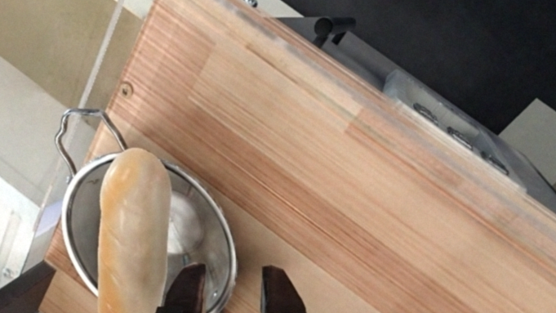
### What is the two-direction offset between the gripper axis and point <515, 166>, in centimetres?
Right by 30 cm, down by 2 cm

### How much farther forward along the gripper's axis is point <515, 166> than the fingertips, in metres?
0.26 m

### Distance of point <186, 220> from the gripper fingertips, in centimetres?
5 cm

